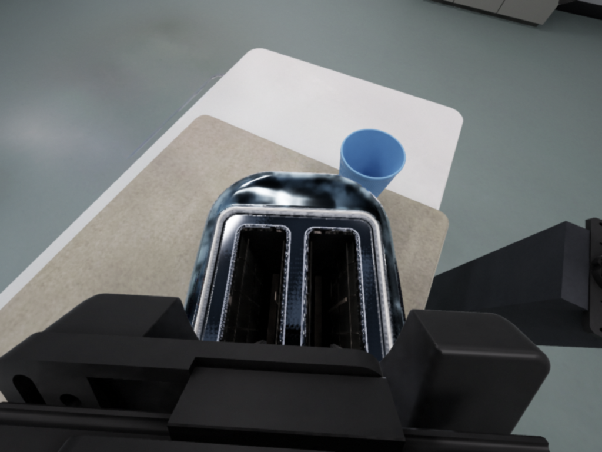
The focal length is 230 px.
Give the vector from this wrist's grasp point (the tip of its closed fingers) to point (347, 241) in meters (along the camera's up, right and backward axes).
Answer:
(0.064, 0.042, -0.052)

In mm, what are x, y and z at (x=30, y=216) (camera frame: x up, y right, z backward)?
(49, -1454, -1244)

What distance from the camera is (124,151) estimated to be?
1.444 meters

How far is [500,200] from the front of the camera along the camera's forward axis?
1.335 metres

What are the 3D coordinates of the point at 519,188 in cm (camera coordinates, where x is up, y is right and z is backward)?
(22.5, 129.5, -137.3)

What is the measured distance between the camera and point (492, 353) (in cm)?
3.9

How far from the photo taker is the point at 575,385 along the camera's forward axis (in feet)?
3.141

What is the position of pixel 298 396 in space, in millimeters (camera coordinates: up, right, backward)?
(-23, 0, -32)

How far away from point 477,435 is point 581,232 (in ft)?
1.796

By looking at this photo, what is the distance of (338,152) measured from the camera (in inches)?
19.40

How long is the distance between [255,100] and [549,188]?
5.853ft

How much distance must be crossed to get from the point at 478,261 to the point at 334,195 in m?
0.558

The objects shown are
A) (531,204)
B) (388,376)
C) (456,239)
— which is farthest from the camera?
(531,204)

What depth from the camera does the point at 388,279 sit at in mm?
159

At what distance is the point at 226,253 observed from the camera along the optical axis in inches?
6.56

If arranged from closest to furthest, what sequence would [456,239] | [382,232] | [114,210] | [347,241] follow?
1. [382,232]
2. [347,241]
3. [114,210]
4. [456,239]

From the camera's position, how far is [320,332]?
255 mm

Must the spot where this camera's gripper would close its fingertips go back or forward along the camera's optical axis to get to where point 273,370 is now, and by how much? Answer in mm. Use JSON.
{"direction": "back", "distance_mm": 111}

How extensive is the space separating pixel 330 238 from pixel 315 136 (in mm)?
378

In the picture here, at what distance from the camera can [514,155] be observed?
1.481m

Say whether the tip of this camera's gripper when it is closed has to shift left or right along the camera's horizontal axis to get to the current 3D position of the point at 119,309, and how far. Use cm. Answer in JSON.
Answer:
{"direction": "left", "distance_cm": 3.4}

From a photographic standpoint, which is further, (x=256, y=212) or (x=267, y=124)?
(x=267, y=124)

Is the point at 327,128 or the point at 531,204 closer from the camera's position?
the point at 327,128

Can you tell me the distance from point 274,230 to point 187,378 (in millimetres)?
144

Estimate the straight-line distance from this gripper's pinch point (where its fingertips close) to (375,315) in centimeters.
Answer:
5.4

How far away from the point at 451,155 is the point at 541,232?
0.699 ft
